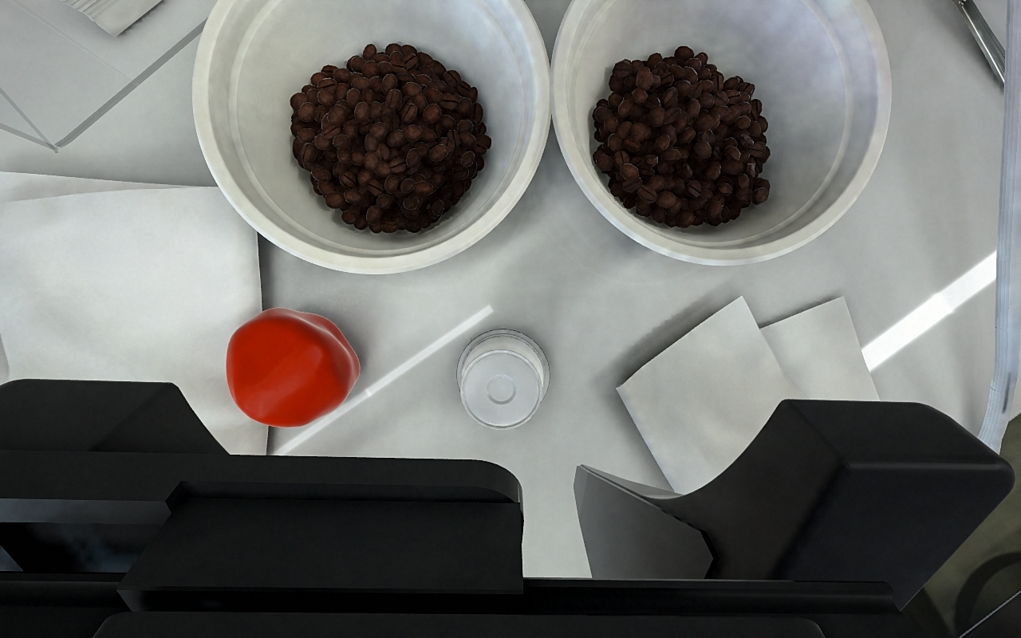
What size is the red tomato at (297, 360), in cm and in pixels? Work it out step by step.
Physical size ≈ 5.7 cm
Edges: (235, 402), (341, 332)
Size in pixels = sqrt((341 - 235)^2 + (402 - 332)^2) = 127 px
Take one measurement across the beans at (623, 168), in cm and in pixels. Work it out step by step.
Physical size ≈ 2.5 cm
Edges: (608, 177), (649, 154)
Size in pixels = sqrt((649 - 608)^2 + (177 - 154)^2) = 47 px
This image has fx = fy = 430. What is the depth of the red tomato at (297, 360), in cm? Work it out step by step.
Distance = focal length * physical size / size in pixels = 430 * 5.7 / 127 = 19.3 cm
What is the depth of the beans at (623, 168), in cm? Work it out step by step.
Distance = focal length * physical size / size in pixels = 430 * 2.5 / 47 = 22.9 cm
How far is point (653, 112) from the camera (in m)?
0.218
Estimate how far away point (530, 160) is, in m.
0.189
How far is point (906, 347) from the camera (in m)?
0.251
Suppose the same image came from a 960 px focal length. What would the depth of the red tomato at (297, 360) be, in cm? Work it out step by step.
Distance = focal length * physical size / size in pixels = 960 * 5.7 / 127 = 43.1 cm
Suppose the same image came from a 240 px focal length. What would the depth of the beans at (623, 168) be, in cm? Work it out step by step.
Distance = focal length * physical size / size in pixels = 240 * 2.5 / 47 = 12.8 cm
